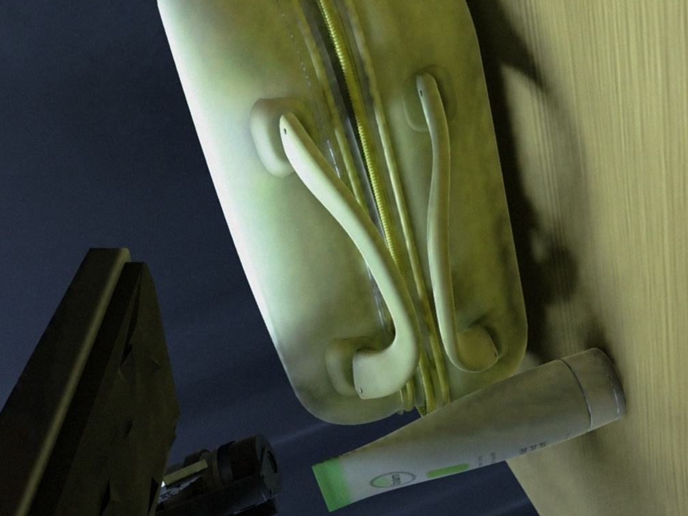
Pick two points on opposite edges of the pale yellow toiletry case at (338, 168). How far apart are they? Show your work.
Actual span: about 14.7 cm
Edges: (221, 205), (492, 120)
Apparent span = sqrt((492 - 221)^2 + (205 - 120)^2) = 284 px
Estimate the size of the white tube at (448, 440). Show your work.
Actual span: about 13.2 cm
Edges: (320, 487), (582, 392)
Apparent span = sqrt((582 - 320)^2 + (487 - 392)^2) = 279 px
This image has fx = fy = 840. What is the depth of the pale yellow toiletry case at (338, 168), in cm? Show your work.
Distance from the camera = focal length * actual span / apparent span = 840 * 14.7 / 284 = 43.5 cm
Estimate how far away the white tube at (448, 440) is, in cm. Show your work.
Distance from the camera = focal length * actual span / apparent span = 840 * 13.2 / 279 = 39.7 cm
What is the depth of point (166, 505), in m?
0.839
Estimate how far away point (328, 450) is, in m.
1.609
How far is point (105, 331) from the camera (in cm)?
7.8
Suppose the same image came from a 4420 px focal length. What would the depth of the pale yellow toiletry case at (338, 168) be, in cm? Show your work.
Distance from the camera = focal length * actual span / apparent span = 4420 * 14.7 / 284 = 228.8 cm
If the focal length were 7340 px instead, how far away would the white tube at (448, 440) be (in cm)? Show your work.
Distance from the camera = focal length * actual span / apparent span = 7340 * 13.2 / 279 = 347.3 cm
